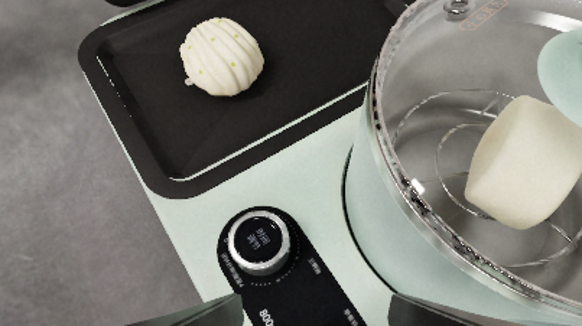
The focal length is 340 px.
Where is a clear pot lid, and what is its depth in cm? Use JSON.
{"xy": [578, 195], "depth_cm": 10.3}
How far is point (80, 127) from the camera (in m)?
0.29
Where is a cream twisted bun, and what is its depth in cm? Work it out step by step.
Pixel: (221, 49)
Endpoints: (182, 57), (262, 57)
Size in the image = 262 - 182 = 80 px
True size ~ 5.5 cm
Distance from the camera = focal length * true size / size in the image = 340 * 5.5 / 80 = 23.4 cm
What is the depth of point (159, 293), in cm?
23.9
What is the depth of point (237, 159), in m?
0.22
